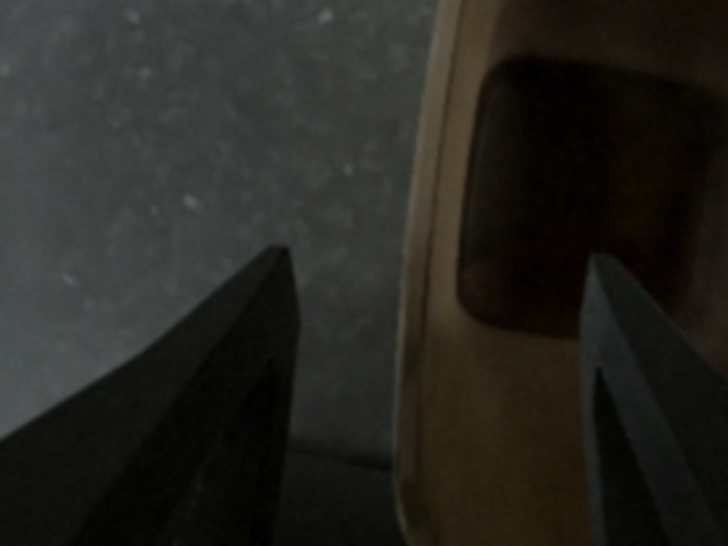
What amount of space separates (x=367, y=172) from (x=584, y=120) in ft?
0.35

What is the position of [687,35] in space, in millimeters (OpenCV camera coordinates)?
(133, -97, 319)

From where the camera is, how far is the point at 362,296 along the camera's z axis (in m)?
0.39

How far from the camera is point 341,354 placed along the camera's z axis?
15.58 inches

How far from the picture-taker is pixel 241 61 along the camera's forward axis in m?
0.39

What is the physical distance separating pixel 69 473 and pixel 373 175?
337 millimetres

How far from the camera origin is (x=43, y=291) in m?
0.39

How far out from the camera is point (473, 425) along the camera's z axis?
0.699ft

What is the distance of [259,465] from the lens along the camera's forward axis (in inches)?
3.95

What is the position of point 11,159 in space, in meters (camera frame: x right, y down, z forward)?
(-0.175, -0.050, 0.391)

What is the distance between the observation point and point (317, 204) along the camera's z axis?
0.39 metres

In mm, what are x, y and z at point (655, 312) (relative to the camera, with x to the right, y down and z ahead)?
(31, 5, 86)

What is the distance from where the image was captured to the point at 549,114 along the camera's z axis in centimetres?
38.6

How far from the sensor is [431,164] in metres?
0.13
